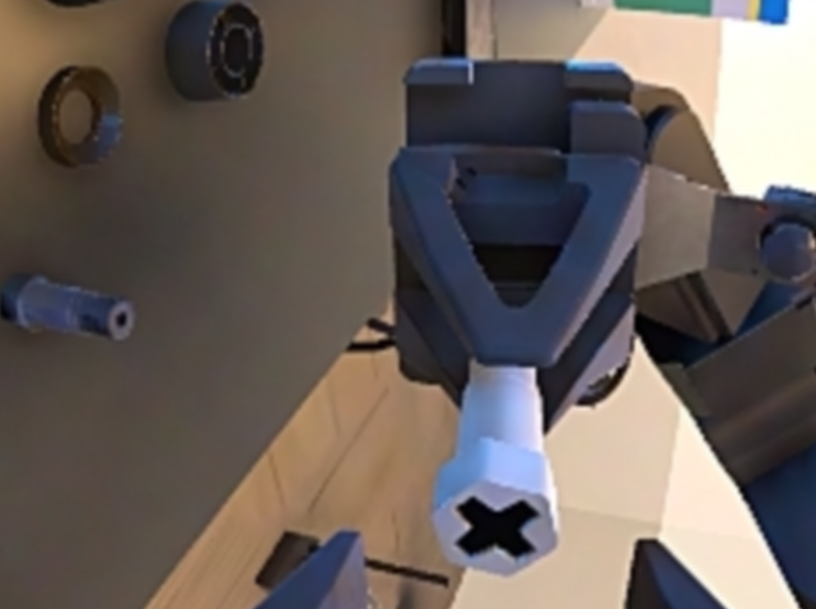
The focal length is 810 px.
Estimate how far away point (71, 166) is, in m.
0.267
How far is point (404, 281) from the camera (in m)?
0.229
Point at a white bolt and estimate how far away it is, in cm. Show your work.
Location: (481, 519)
Edges: (441, 469), (549, 469)
Apparent size = 549 − 441 = 108 px
Physical size ≈ 1.8 cm
Distance from the camera = focal length × physical size ÷ apparent size = 810 × 1.8 ÷ 108 = 13.5 cm
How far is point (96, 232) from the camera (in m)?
0.294
